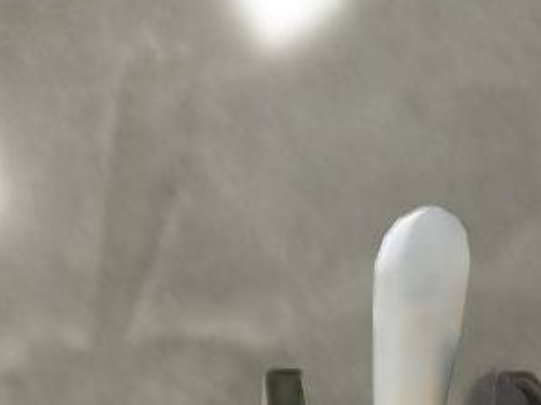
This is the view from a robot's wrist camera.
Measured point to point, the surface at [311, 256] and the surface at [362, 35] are 64 millimetres apart.
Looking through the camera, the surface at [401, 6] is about 253 millimetres away.
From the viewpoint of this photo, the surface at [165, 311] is 232 millimetres away.
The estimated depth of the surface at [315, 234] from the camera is 239 millimetres.
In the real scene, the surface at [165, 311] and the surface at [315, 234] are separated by 45 millimetres, point to point.
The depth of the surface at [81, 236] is 235 millimetres.
